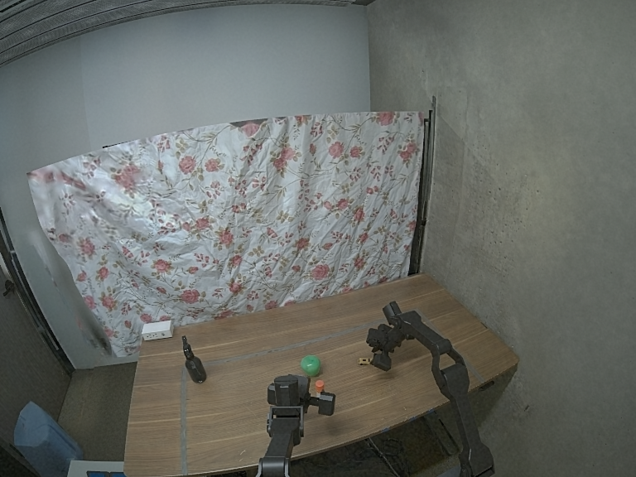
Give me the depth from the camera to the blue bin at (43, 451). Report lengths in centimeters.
I'd say 95.3 centimetres.
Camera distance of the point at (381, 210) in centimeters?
It's 139.4 centimetres away.
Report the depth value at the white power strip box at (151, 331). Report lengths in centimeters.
The white power strip box at (151, 331) sits about 118.2 centimetres away.
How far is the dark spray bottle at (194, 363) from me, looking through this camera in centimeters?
Around 96.1 centimetres.
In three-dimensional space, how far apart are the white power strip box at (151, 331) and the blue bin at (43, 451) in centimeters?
I'd say 119.4 centimetres.
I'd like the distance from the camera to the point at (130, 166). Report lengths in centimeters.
Somewhere near 92.7 centimetres.
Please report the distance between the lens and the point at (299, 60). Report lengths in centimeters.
171.3 centimetres.
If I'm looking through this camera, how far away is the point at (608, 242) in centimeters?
60.6 centimetres, roughly.
